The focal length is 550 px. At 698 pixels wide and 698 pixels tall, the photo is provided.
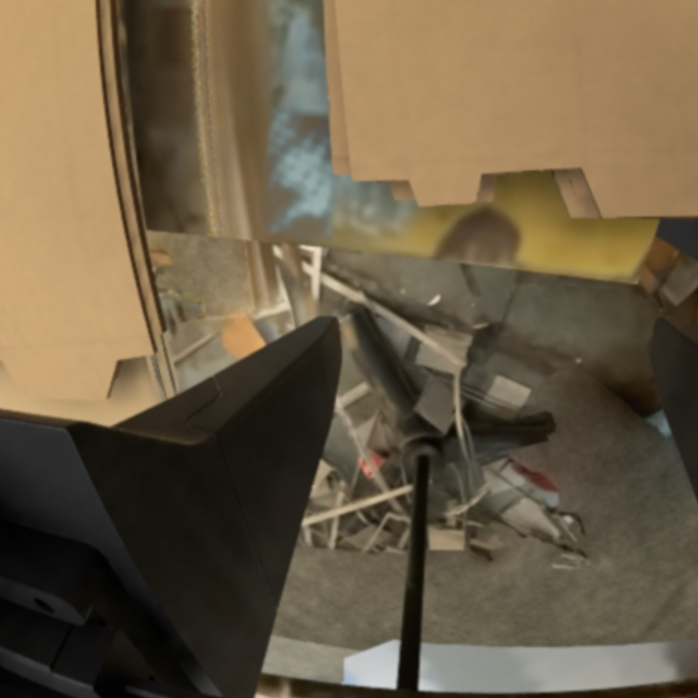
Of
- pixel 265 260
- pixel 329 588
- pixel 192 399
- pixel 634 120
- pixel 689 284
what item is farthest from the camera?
pixel 329 588

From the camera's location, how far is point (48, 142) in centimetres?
12.3

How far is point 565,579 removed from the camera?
1.092 m

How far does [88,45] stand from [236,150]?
5.8 cm

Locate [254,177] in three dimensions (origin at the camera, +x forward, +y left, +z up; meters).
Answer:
(0.161, 0.030, 0.052)

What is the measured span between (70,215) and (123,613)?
0.110 m

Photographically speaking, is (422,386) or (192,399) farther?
(422,386)

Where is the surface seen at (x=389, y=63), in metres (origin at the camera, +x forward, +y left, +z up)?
(0.118, -0.008, 0.068)

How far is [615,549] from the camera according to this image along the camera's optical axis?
3.408 feet

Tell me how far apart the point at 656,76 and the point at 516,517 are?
105.5cm

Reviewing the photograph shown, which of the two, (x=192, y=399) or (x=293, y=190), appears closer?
(x=192, y=399)

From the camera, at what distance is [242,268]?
0.937 metres

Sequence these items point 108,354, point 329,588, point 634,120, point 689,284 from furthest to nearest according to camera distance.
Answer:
point 329,588, point 689,284, point 108,354, point 634,120

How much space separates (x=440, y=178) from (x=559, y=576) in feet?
3.917

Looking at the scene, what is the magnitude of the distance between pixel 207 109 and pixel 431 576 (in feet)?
3.827

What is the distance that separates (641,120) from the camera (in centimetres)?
11.1

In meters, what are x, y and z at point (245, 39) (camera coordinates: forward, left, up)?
(0.145, 0.034, 0.091)

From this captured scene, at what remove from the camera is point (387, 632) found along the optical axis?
1.251 metres

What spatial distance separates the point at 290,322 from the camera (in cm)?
92.1

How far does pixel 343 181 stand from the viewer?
156mm

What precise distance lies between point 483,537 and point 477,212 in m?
1.047

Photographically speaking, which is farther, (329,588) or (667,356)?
(329,588)

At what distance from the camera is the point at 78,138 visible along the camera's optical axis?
121 millimetres
